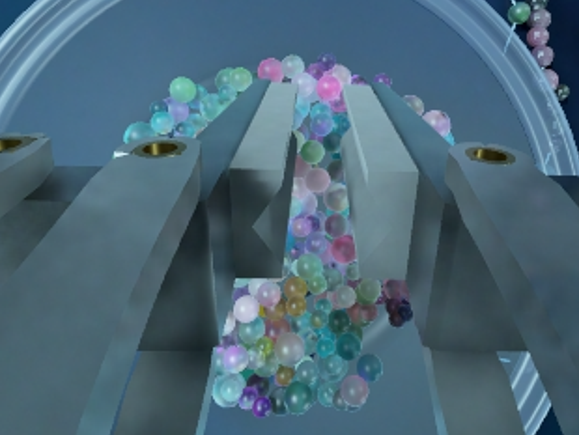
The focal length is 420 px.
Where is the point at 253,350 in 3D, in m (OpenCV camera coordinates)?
(-0.010, 0.038, 0.134)

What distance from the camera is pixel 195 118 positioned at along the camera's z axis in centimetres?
14.4

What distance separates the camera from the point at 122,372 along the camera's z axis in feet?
0.089

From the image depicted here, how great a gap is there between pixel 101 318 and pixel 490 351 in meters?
0.052

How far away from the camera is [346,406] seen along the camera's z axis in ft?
0.423

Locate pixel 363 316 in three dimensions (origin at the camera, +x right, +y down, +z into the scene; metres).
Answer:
(0.025, 0.030, 0.138)

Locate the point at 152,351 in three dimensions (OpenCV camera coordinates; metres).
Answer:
(-0.018, 0.017, 0.061)

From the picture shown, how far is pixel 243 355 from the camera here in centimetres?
13.1

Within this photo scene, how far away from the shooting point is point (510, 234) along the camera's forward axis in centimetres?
3.3

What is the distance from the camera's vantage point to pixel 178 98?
136 mm

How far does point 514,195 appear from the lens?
0.039 m

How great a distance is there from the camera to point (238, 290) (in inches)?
5.83

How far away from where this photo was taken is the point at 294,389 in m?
0.129
